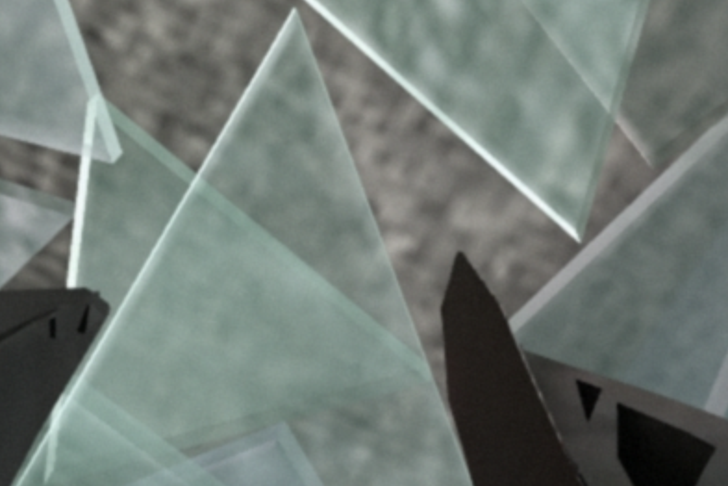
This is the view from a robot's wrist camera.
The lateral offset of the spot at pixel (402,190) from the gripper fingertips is 0.7 in to the right.
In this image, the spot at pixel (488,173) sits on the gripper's right.
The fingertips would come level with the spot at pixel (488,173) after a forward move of 0.6 in.
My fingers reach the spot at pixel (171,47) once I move 0.5 in to the left, 1.0 in up and 0.8 in forward.
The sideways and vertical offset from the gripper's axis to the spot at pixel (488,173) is 1.1 in to the right and 0.4 in up.
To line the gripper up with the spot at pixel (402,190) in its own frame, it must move 0.3 in up.
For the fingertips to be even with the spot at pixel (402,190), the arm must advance 0.7 in.
